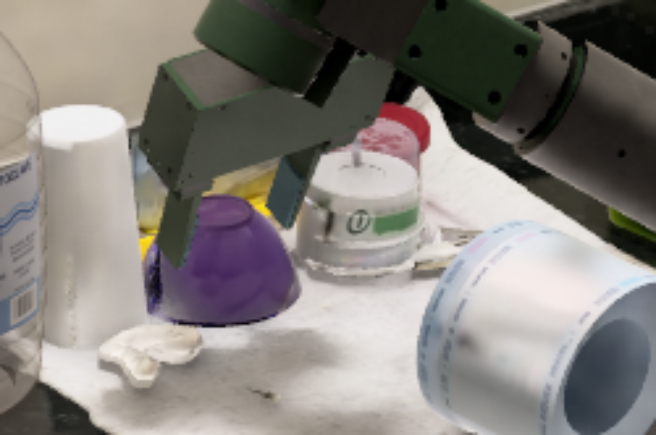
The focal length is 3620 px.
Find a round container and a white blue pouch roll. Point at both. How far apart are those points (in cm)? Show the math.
Round container: pixel (389, 224), depth ≈ 242.2 cm
White blue pouch roll: pixel (520, 331), depth ≈ 212.3 cm
Difference in the image plane ≈ 11.1 cm
Depth difference = 242.2 - 212.3 = 29.9 cm
Distance = √(difference in the image plane² + depth difference²) = √(11.1² + 29.9²) = 31.9 cm
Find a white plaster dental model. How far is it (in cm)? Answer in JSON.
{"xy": [143, 347], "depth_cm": 232.4}
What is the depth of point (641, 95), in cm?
179.1
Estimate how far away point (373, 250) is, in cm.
242.6
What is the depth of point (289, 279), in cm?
240.3
